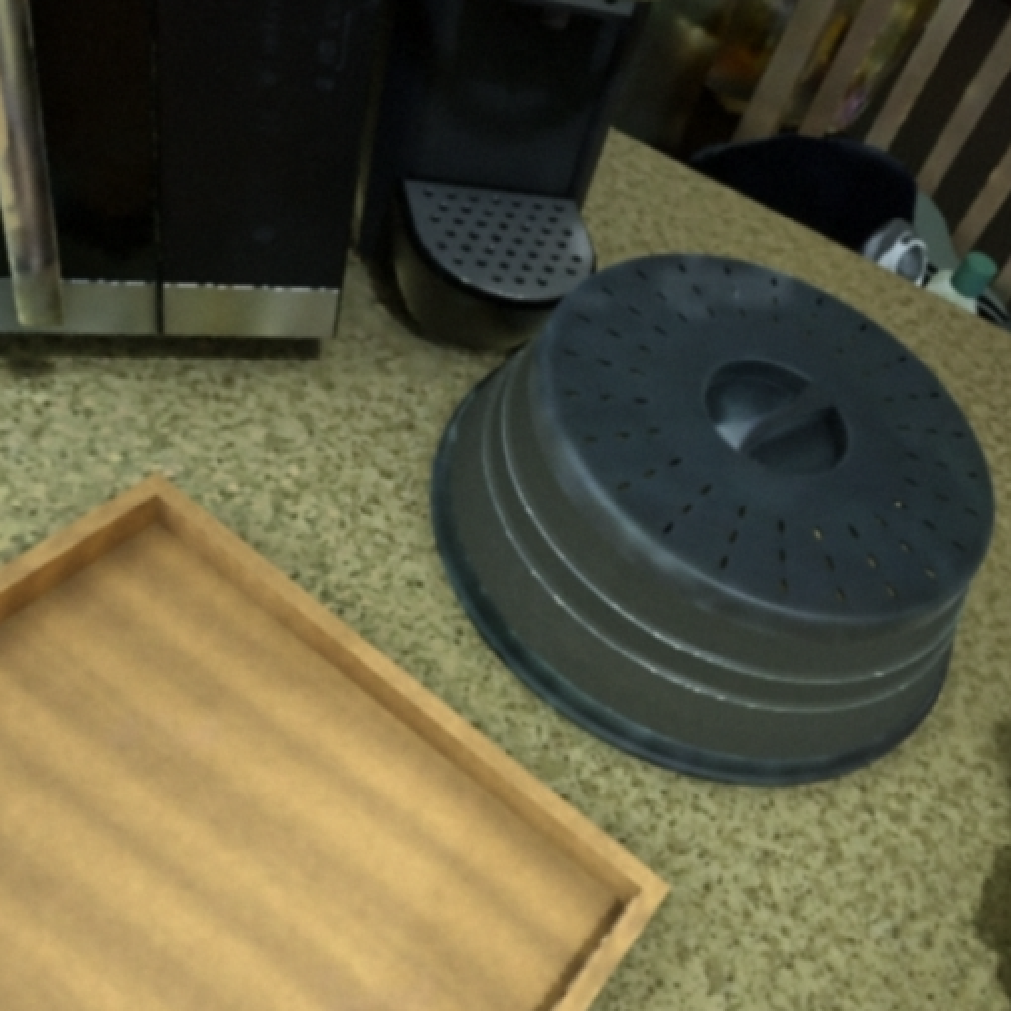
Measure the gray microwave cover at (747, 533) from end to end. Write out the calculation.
True span ≈ 23.8 cm
Edges: (467, 393), (955, 637)
Span in the image = sqrt((955 - 467)^2 + (637 - 393)^2) = 546 px
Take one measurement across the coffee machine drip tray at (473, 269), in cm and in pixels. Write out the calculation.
True span ≈ 7.6 cm
Edges: (478, 349), (498, 190)
Span in the image = sqrt((498 - 478)^2 + (349 - 190)^2) = 160 px
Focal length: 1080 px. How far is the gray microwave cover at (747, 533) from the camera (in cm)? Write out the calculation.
Depth = focal length * true span / span in the image = 1080 * 23.8 / 546 = 47.1 cm
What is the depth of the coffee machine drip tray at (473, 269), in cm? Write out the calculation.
Depth = focal length * true span / span in the image = 1080 * 7.6 / 160 = 51.3 cm
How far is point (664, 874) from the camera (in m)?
0.413
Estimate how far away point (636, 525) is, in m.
0.396
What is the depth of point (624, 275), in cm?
47.8
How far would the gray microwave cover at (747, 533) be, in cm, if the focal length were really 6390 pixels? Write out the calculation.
Depth = focal length * true span / span in the image = 6390 * 23.8 / 546 = 278.5 cm
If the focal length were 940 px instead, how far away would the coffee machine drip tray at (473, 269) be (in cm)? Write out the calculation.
Depth = focal length * true span / span in the image = 940 * 7.6 / 160 = 44.6 cm
